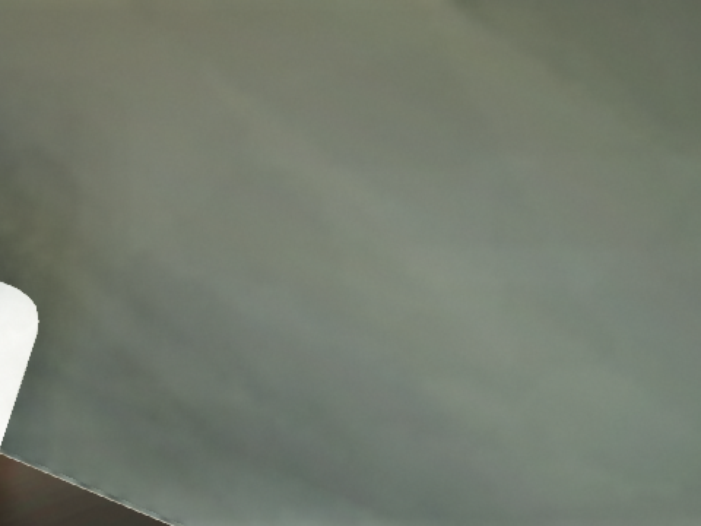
At what distance from the camera does the point at <256, 108> appear in centimeters?
51.5 cm
How far is the point at <158, 82> from me, looking through this camera in centimeters?
52.3 cm
What's the depth of the point at <250, 12> in this frame in centimeters?
50.5 cm
Which has the larger distance to the camera, the point at <192, 367> or the point at <676, 103>?
The point at <192, 367>
